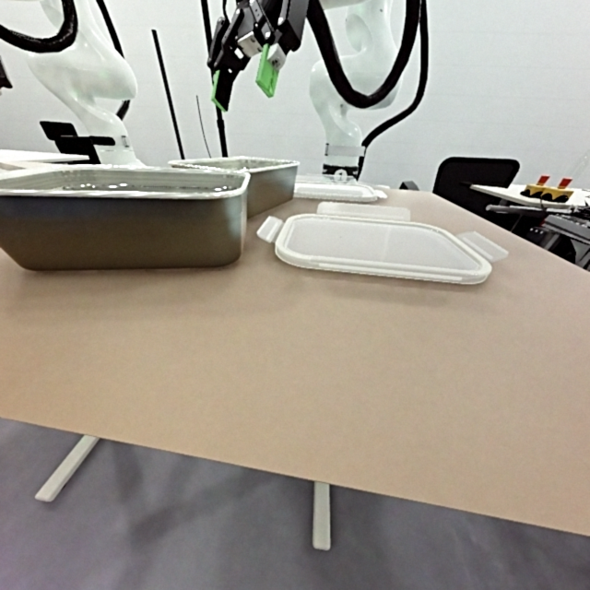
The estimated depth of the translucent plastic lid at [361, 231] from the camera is 239 mm.
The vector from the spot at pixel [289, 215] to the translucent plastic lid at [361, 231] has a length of 121 mm.
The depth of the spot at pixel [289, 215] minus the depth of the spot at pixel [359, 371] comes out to 209 mm.
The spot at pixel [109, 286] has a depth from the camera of 151 mm.
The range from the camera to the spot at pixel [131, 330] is 118 mm.
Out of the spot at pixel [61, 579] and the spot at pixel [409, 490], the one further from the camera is the spot at pixel [61, 579].
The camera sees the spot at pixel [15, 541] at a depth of 610 mm.
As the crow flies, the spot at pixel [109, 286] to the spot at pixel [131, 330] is 59 mm.
